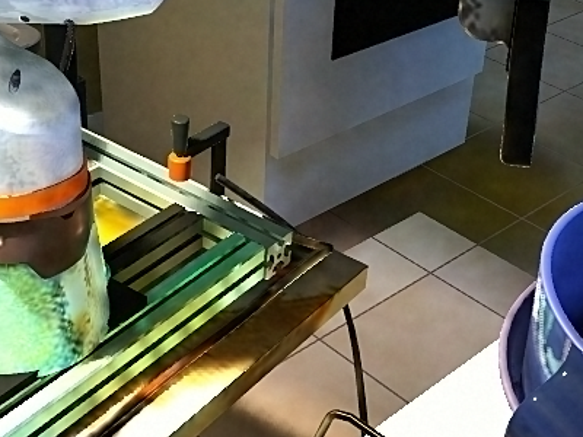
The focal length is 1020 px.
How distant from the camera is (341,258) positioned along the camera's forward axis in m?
1.059

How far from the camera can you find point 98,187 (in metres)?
1.115

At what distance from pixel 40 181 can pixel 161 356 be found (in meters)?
0.236

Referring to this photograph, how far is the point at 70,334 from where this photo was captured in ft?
2.747

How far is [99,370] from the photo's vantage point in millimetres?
852

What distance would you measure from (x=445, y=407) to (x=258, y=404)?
1.344 metres

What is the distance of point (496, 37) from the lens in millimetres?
219

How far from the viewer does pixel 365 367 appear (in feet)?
6.794

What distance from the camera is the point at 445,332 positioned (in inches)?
85.38

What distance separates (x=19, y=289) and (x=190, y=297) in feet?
0.576

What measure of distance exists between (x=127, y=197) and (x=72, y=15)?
1.388ft

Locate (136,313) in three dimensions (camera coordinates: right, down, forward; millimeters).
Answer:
(-134, 83, 907)

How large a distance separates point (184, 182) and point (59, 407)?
32.4 centimetres

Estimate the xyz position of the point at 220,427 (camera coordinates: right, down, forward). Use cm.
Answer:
(-13.0, 38.7, 192.5)

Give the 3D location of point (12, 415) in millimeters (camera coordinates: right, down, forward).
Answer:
(-211, 150, 803)

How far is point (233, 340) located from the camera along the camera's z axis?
94.8 cm

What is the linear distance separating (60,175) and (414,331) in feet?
4.896

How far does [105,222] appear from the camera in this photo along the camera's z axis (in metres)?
1.087
